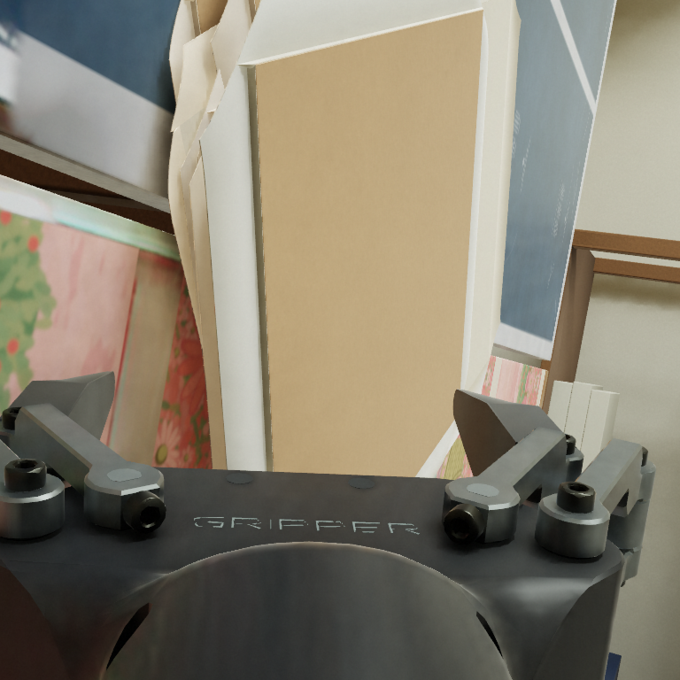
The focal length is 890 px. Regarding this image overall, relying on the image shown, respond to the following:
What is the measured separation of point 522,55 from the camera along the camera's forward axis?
0.64 meters

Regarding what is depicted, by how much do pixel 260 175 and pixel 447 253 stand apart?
16.1 centimetres

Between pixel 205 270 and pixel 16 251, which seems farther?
pixel 205 270

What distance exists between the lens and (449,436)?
41.4cm

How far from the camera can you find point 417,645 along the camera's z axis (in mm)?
80

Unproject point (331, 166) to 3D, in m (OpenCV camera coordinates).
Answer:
(-0.002, -0.047, 0.243)

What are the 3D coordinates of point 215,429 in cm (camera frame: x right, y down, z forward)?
(-4.0, 2.9, 28.1)

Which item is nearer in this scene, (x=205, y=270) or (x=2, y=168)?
(x=205, y=270)

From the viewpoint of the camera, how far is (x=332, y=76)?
0.770 feet

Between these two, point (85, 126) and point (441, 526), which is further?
point (85, 126)

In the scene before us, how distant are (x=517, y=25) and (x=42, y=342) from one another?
279 millimetres

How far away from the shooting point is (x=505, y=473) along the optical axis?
137mm

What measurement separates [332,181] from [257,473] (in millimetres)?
119

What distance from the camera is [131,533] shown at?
122mm

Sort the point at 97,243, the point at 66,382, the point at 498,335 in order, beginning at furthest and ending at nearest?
the point at 498,335 > the point at 97,243 > the point at 66,382

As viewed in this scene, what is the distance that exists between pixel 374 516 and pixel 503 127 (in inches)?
12.45

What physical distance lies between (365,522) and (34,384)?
0.302 feet

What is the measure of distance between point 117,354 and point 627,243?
1.65 m

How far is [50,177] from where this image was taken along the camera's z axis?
0.52 metres

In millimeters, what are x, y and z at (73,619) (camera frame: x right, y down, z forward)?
(-33, 34, 107)

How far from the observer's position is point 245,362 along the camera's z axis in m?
0.22

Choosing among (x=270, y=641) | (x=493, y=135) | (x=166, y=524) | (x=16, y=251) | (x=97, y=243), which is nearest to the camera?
(x=270, y=641)

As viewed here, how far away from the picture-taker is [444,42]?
0.31 m
